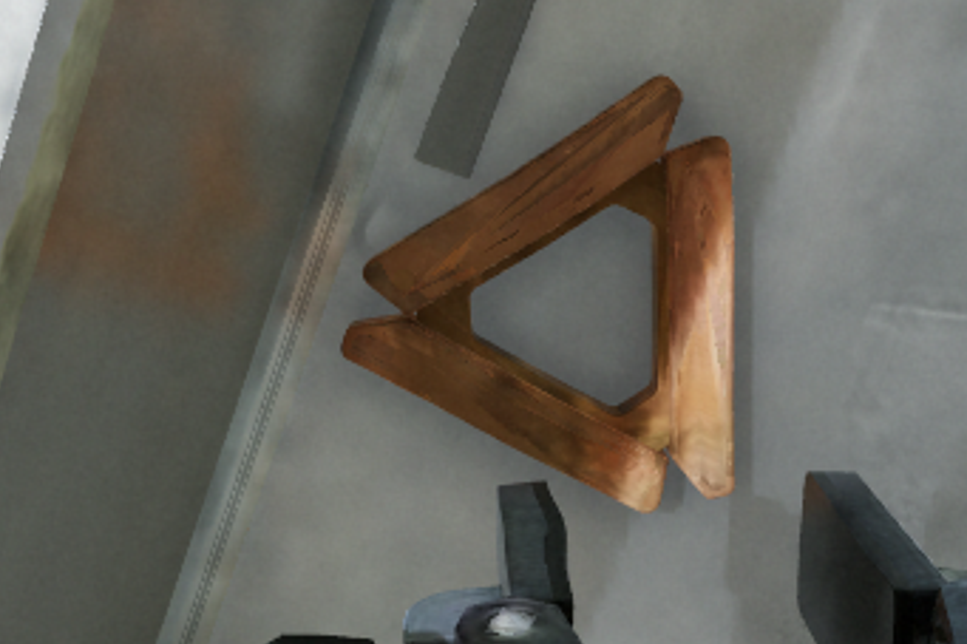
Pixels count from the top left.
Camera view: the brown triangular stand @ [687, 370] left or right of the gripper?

right

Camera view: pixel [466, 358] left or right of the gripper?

left

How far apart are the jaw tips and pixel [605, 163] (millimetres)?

about 95mm

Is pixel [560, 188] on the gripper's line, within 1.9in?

yes

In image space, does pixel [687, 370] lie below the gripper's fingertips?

no

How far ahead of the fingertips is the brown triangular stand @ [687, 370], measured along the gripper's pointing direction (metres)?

about 0.080m

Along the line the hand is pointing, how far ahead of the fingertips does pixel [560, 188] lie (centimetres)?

about 8.6cm

